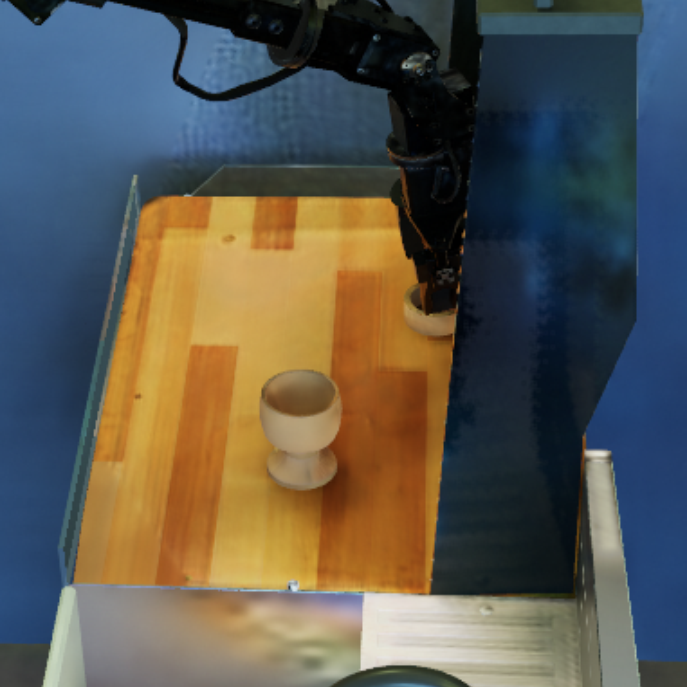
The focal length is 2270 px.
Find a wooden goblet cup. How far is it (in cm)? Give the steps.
Position in the image: (298, 413)
Opposite edges: (301, 369), (301, 490)
Span in pixels = 490 - 369 = 121 px
True span ≈ 7.1 cm
Distance = focal length × true span / span in pixels = 2270 × 7.1 / 121 = 133.2 cm
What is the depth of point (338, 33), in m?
1.301
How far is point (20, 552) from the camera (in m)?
1.941
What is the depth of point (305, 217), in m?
1.559
